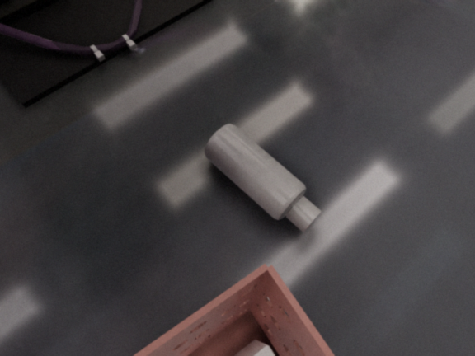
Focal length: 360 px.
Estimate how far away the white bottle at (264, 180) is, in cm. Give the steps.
Actual size ≈ 8.4 cm
Edge pixels: (212, 136), (312, 221)
Size in the image = √((312 − 212)² + (221 − 136)²) = 131 px
Distance from the camera = focal length × actual size ÷ size in the image = 360 × 8.4 ÷ 131 = 23.1 cm
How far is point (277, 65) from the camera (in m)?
0.300
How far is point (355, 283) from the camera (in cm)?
23.8
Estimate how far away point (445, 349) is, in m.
0.227
